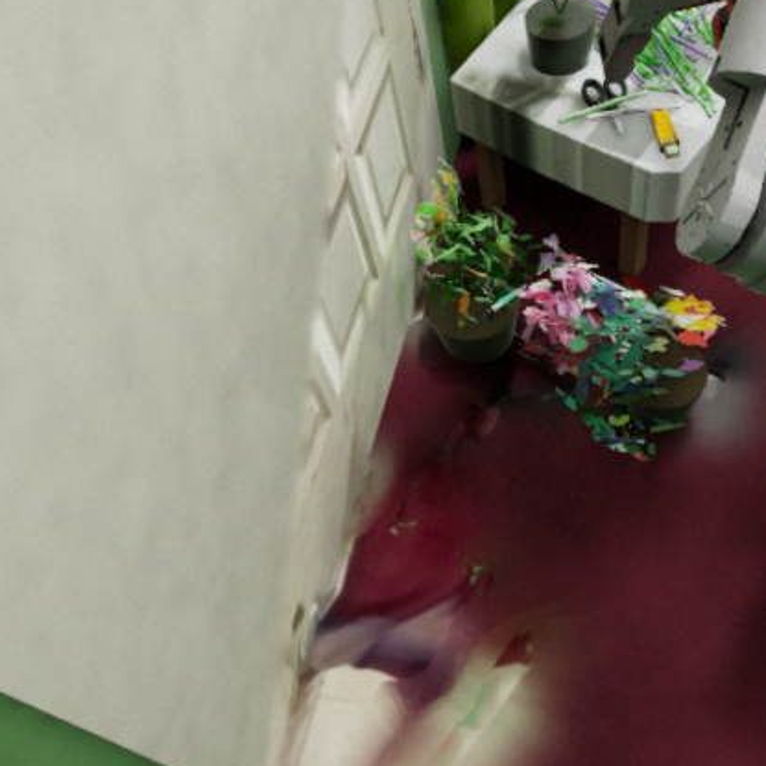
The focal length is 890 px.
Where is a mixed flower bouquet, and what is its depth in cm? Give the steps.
Pixel: (669, 388)
Endpoints: (572, 408), (628, 277)
Size in the image = √((628 - 572)² + (408 - 277)²) = 142 px
Real size ≈ 20.3 cm
Depth = focal length × real size / size in the image = 890 × 20.3 / 142 = 127.2 cm
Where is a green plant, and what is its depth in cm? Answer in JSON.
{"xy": [464, 329], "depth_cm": 129.8}
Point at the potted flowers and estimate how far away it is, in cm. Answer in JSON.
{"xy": [558, 26], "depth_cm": 121.2}
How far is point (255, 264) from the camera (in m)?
0.869
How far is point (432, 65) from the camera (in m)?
1.367
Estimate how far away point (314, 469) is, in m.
1.103
